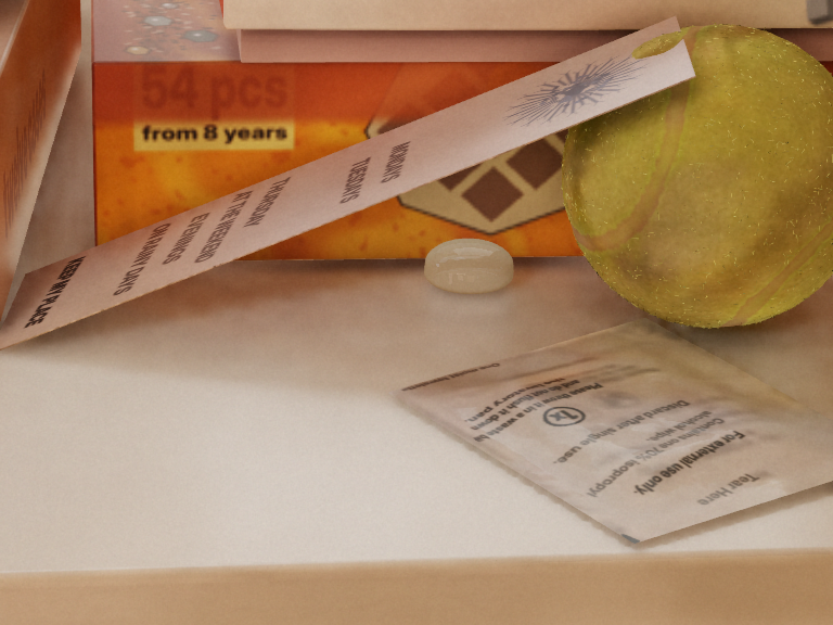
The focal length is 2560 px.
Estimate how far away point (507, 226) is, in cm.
57.1
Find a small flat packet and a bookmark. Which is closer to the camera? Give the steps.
Small flat packet: pixel (640, 432), depth: about 47.8 cm
Bookmark: pixel (229, 232), depth: about 52.6 cm
Depths: 47.8 < 52.6
Closer: small flat packet
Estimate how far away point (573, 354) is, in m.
0.519
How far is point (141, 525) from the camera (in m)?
0.445
